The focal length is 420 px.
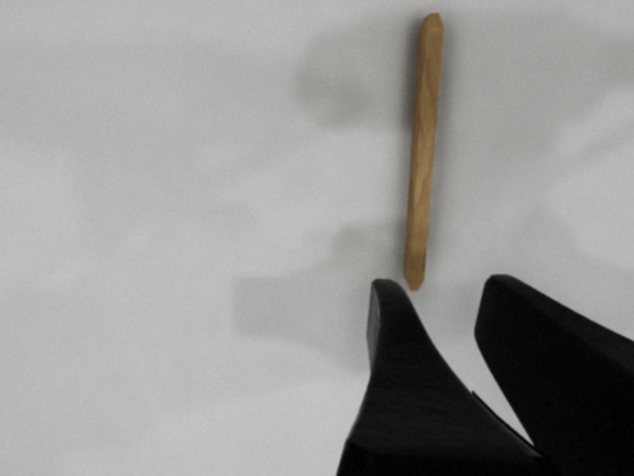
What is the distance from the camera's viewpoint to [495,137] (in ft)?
0.45

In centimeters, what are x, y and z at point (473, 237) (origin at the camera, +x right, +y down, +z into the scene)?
(5.1, 0.0, 14.5)

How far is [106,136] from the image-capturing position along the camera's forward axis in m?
0.12

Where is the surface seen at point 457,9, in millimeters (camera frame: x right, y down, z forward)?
(40, -66, 125)

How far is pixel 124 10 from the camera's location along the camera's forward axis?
0.12 metres

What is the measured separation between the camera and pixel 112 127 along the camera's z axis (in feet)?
0.41

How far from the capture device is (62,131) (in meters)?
0.12

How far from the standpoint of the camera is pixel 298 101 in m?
0.13

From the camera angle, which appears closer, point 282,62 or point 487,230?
point 282,62

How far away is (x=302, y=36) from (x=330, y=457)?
5.95 inches

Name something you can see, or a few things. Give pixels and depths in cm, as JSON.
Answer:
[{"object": "wooden strip", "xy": [422, 196], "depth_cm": 13.2}]

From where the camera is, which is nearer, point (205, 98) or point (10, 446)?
point (205, 98)

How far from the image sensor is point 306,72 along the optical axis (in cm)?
12.6

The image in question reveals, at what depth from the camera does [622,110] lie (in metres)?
0.14

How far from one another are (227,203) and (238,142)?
0.02 m

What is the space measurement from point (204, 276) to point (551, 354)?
10.0cm

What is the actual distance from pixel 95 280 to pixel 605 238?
0.17m
